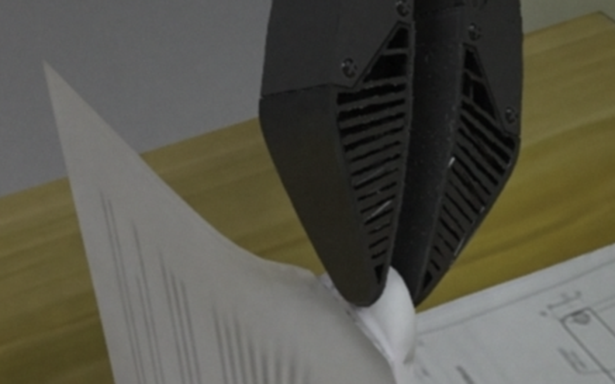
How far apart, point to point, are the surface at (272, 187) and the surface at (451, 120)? 16.4 inches
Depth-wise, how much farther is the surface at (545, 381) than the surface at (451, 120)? 11.1 inches
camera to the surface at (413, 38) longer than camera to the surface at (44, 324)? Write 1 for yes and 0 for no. 0
